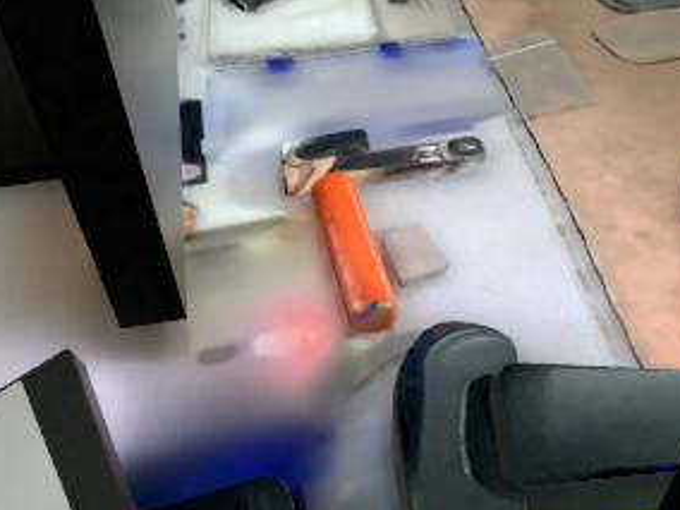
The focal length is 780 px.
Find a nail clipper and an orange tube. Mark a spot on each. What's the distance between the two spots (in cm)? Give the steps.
Nail clipper: pixel (317, 152), depth ≈ 32.6 cm
Orange tube: pixel (348, 228), depth ≈ 28.5 cm
Difference in the image plane ≈ 3.3 cm
Depth difference = 32.6 - 28.5 = 4.1 cm
Straight-line distance = √(difference in the image plane² + depth difference²) = √(3.3² + 4.1²) = 5.3 cm
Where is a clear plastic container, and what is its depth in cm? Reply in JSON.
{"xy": [671, 34], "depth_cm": 37.1}
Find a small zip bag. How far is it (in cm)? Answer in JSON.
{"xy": [535, 56], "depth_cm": 37.0}
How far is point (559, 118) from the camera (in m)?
0.339
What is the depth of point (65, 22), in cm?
17.7
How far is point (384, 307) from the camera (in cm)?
26.3
